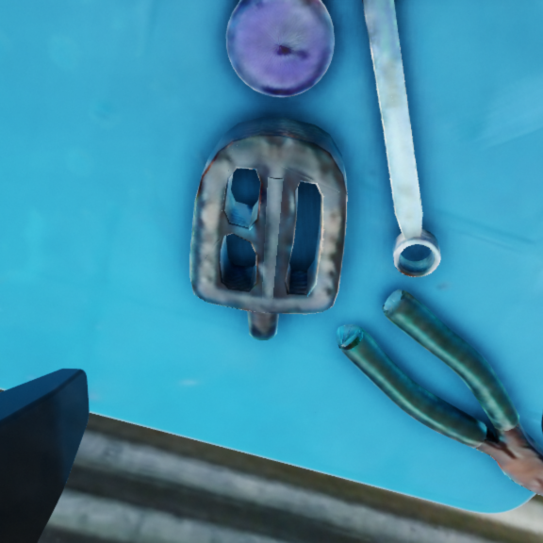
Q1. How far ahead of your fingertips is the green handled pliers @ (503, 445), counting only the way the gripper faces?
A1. 18.0cm.

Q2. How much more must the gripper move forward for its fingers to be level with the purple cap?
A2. 12.3cm.

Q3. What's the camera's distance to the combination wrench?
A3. 21.4cm.

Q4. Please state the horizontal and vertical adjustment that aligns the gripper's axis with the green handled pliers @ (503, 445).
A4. 11.5cm right / 12.6cm down.

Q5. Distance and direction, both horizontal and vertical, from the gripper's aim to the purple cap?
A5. 1.1cm left / 7.1cm up.

